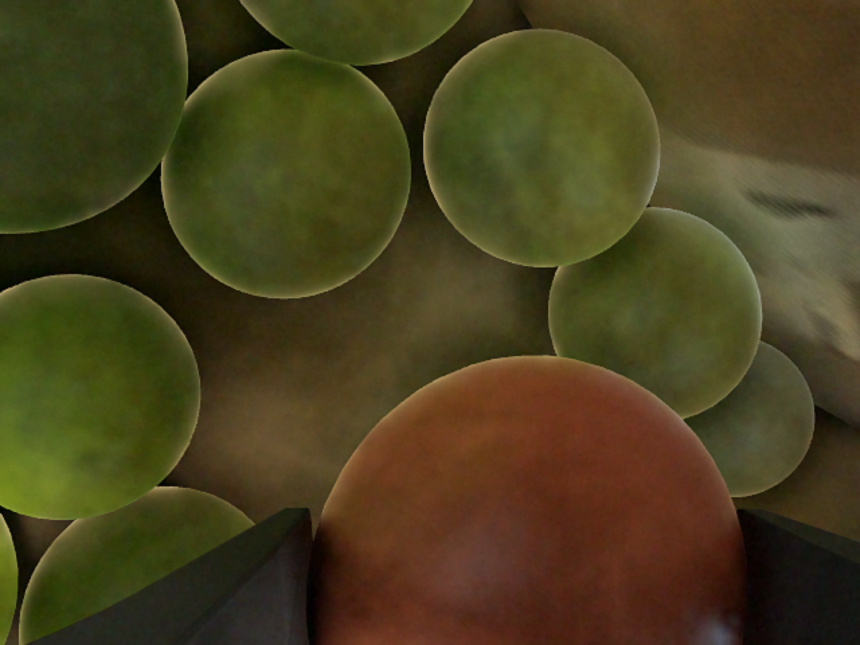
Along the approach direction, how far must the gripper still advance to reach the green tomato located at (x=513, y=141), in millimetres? Around 31 millimeters
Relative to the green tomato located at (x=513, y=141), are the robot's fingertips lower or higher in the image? Lower
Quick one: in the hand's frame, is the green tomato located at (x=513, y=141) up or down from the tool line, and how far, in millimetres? 41 millimeters up
